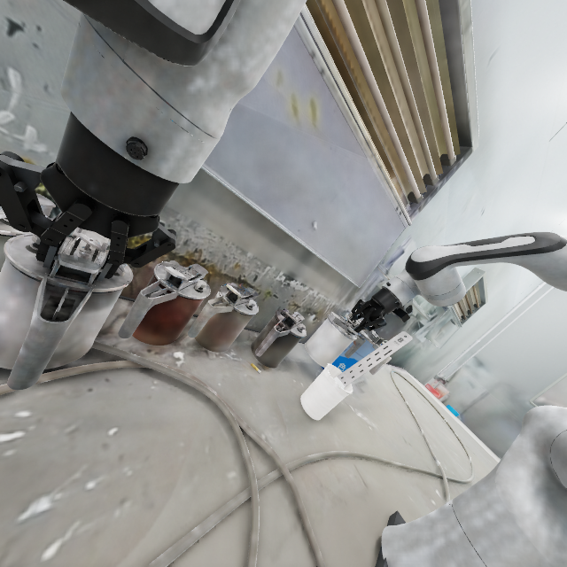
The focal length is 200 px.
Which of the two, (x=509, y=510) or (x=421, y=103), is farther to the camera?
(x=421, y=103)

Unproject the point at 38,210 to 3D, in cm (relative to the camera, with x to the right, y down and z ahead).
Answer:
(-22.7, -6.8, 18.5)

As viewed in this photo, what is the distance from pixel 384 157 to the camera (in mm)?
495

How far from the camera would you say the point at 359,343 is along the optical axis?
69.6 centimetres

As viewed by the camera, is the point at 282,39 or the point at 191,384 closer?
the point at 282,39

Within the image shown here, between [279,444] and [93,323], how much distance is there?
0.389 metres

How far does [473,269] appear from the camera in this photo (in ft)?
4.150

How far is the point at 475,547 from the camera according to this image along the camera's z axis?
272 millimetres

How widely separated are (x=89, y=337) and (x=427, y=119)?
0.810 meters

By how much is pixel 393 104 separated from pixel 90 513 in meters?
0.793

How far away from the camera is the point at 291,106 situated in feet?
1.105

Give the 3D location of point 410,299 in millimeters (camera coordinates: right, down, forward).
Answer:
(391, 48, 615)

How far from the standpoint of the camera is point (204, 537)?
239 millimetres

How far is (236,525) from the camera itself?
0.265 meters

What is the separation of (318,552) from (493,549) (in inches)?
9.00

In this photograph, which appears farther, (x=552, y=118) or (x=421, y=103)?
(x=552, y=118)

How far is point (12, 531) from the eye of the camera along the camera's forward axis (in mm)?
173
